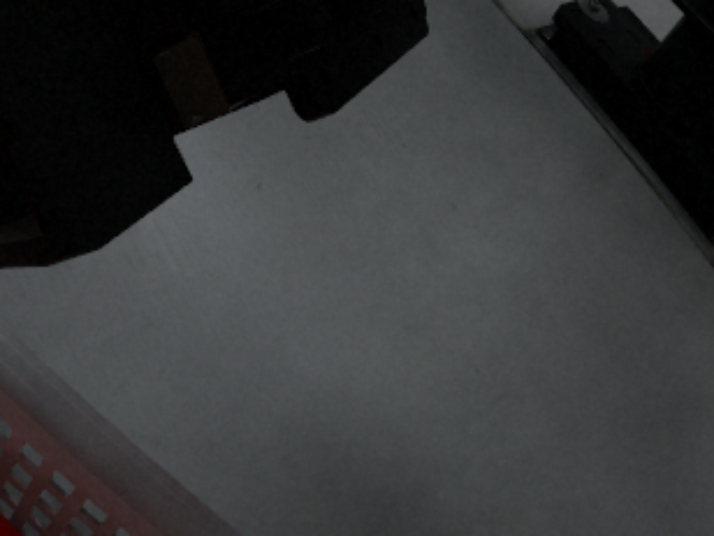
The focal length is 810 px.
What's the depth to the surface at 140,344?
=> Maybe 325mm.
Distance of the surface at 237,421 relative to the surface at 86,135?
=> Somewhere around 255mm.
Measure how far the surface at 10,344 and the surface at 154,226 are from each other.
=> Looks like 169mm.
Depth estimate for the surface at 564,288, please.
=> 435mm, roughly.
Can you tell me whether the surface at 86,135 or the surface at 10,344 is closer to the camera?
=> The surface at 86,135.
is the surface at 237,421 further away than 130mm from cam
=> Yes
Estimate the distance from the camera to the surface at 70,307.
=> The surface at 70,307 sits about 320mm away.
